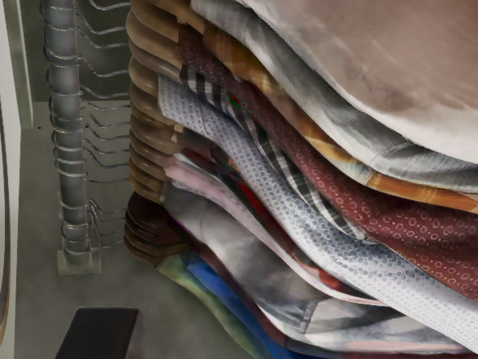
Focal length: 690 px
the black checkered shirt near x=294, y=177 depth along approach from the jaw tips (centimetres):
42.0
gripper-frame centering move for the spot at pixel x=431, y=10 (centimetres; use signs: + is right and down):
+9.1, +2.7
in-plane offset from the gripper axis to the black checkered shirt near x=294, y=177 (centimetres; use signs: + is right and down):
+0.3, +15.7
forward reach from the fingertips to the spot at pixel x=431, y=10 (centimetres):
39.6
